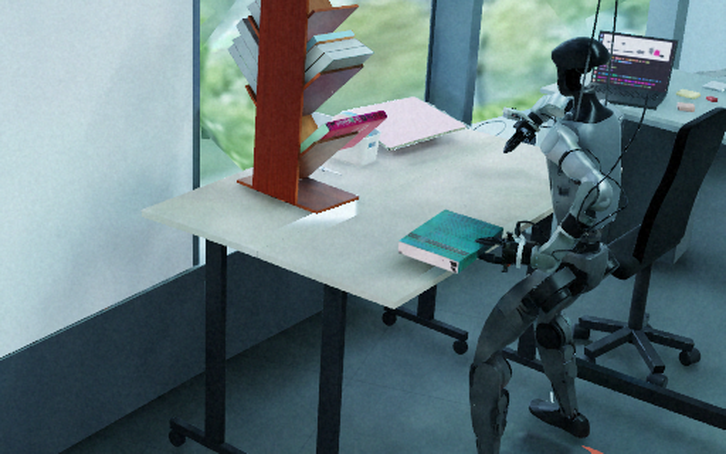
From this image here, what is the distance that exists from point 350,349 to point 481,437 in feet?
2.846

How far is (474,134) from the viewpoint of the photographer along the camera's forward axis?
389.9cm

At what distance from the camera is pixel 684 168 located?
368.6cm

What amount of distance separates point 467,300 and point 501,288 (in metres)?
0.178

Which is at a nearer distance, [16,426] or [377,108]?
[16,426]

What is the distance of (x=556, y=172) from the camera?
305.8 centimetres

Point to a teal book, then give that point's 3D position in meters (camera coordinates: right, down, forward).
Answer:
(453, 237), at (0.220, 0.026, 2.973)

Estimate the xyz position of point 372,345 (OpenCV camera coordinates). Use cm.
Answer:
(3.1, 40.3, 413.8)

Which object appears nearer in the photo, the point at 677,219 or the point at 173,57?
the point at 173,57

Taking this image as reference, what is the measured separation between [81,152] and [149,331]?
26.28 inches

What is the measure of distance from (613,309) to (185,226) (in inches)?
78.09

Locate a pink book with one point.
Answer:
(342, 126)

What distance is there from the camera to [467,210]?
329.0 centimetres

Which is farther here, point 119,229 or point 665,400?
point 665,400

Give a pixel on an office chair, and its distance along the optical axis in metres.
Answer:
[652, 236], 3.798 metres

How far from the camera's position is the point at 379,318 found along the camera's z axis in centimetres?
432.5

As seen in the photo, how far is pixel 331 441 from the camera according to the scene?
3096 millimetres

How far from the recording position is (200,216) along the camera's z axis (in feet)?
10.348

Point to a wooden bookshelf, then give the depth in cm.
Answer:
[298, 17], 306.4 cm

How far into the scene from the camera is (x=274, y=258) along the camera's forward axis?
9.662 ft

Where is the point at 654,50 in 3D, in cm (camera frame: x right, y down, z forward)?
(110.6, -67.0, 461.3)
